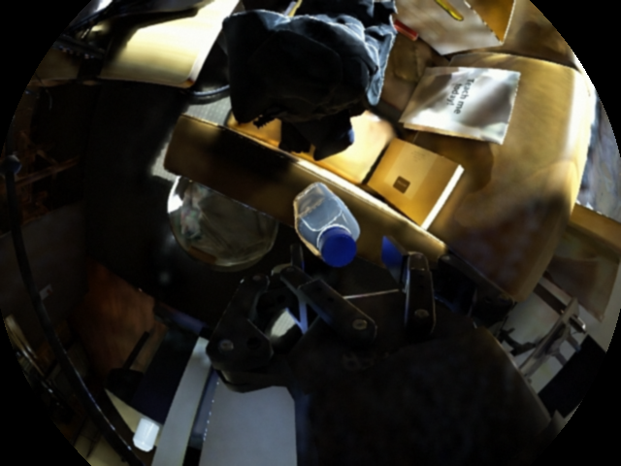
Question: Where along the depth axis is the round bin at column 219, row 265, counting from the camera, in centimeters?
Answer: The depth is 78.9 cm.

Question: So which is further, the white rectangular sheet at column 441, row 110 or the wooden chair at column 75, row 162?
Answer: The wooden chair is farther.

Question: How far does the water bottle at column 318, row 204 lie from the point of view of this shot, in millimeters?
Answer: The water bottle at column 318, row 204 sits about 222 mm away.

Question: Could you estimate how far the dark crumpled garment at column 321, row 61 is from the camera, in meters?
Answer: Maybe 0.164 m.

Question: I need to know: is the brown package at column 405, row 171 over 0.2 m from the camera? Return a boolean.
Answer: True

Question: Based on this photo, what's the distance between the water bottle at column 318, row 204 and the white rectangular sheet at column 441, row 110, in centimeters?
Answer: About 45.2 cm apart.

